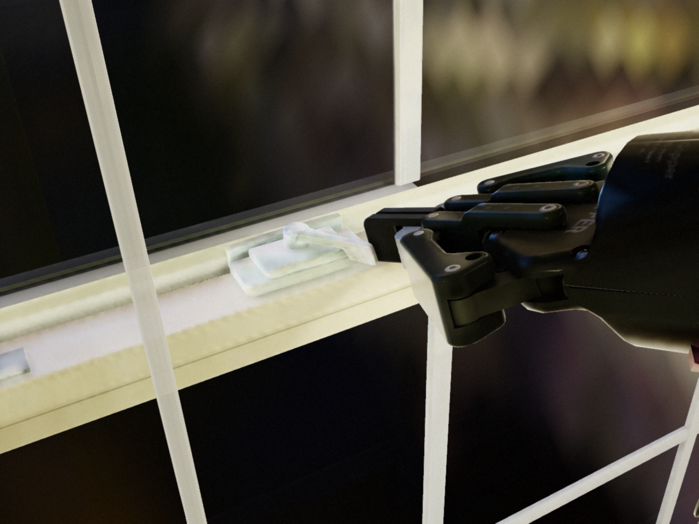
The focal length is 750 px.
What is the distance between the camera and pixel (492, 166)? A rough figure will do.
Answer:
approximately 42 cm
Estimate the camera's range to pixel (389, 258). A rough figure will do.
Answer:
approximately 35 cm
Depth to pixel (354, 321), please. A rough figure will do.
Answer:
approximately 37 cm
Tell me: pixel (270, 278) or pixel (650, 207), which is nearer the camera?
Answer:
pixel (650, 207)
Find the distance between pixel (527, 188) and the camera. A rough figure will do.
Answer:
approximately 30 cm
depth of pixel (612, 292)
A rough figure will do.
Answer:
approximately 24 cm
